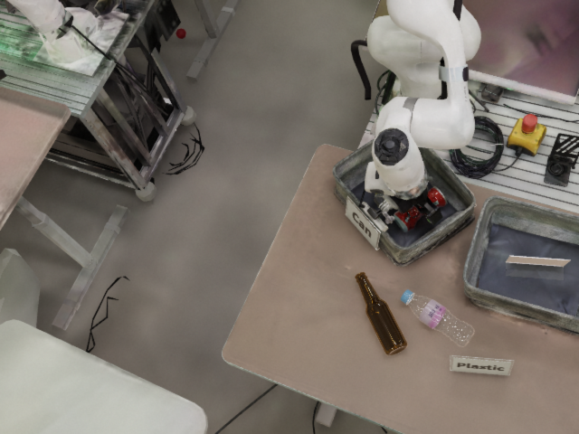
The plastic sign near x=521, y=265 sits 1.48 m from the camera.
The cable coil near x=476, y=173 appears at a camera distance of 1.73 m.
Comparing the small dark grey box near x=493, y=94 with the clear plastic bottle near x=455, y=328, the object at greater depth is the small dark grey box.
From the camera's viewpoint, the closer of the phone stand near x=554, y=167 and the brown glass bottle near x=379, y=316 is the brown glass bottle.
When the point at x=29, y=42 and the point at x=355, y=215 are compared by camera distance, the farther is the point at x=29, y=42.
